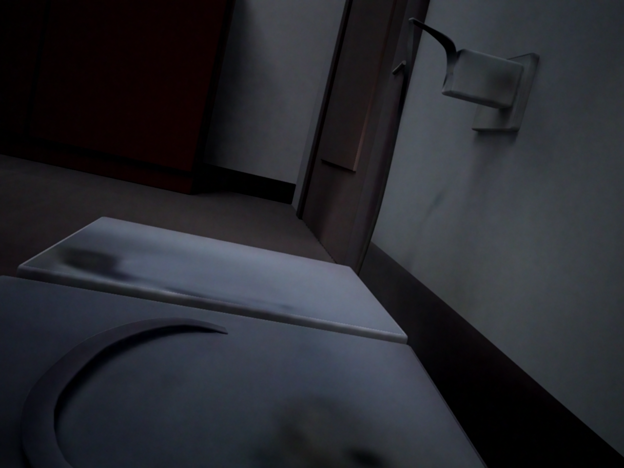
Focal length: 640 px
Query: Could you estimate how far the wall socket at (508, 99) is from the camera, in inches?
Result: 25.9 in.
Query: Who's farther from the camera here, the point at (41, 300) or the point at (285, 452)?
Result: The point at (41, 300).
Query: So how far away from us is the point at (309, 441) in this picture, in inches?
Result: 8.7 in.
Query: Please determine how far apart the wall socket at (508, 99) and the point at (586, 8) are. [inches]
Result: 4.5 in.
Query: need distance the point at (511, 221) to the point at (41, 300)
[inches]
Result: 18.3 in.
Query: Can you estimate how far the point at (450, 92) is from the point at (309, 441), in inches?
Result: 20.1 in.
